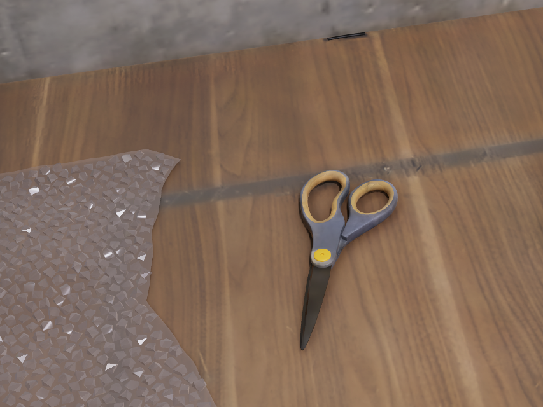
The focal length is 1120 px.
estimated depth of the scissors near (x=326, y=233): 92.9cm
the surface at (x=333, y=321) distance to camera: 87.0cm
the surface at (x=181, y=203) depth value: 99.7cm
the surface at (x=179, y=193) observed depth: 100.8cm
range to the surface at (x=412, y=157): 100.9cm
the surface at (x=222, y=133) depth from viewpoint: 106.7cm
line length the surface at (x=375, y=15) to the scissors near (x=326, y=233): 32.5cm
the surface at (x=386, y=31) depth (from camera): 116.8cm
